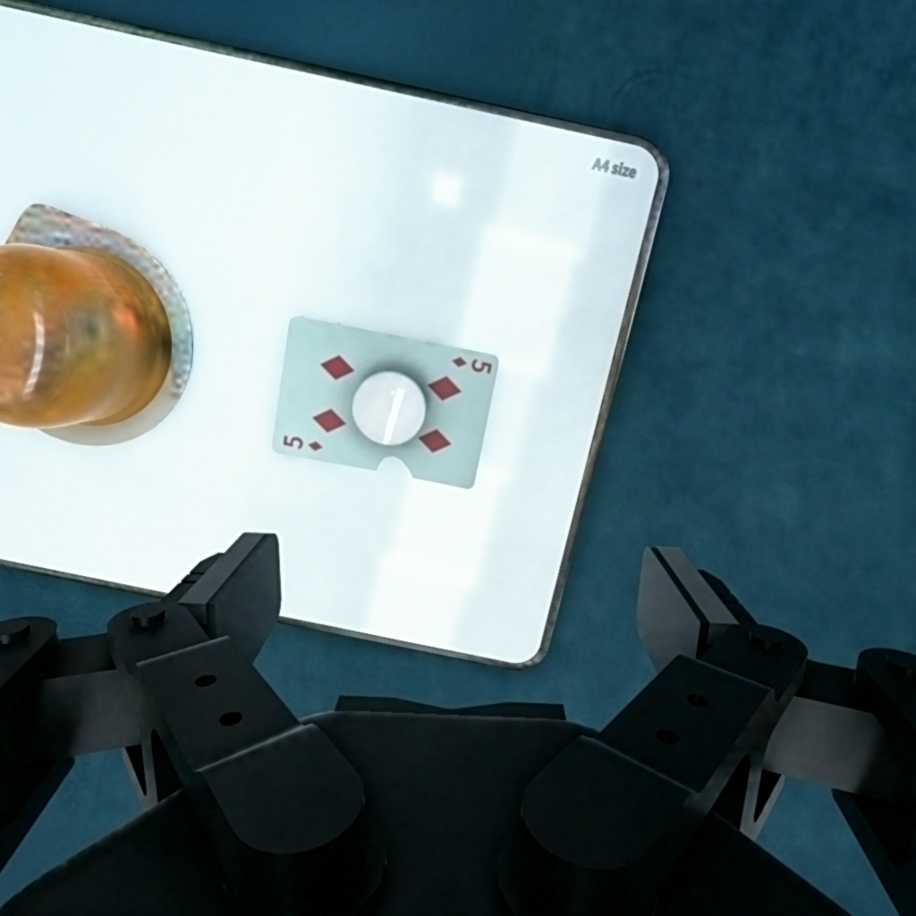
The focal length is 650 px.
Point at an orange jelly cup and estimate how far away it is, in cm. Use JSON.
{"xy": [116, 373], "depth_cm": 23.2}
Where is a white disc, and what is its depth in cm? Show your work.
Position in the image: (387, 415)
Edges: (352, 408), (426, 408)
Size in pixels = 426 - 352 = 74 px
True size ≈ 2.9 cm
Depth = focal length * true size / size in pixels = 650 * 2.9 / 74 = 25.5 cm
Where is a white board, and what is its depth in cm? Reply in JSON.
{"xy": [458, 209], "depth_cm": 24.9}
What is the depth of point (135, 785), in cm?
10.0
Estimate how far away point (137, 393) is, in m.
0.256
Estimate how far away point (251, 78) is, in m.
0.243
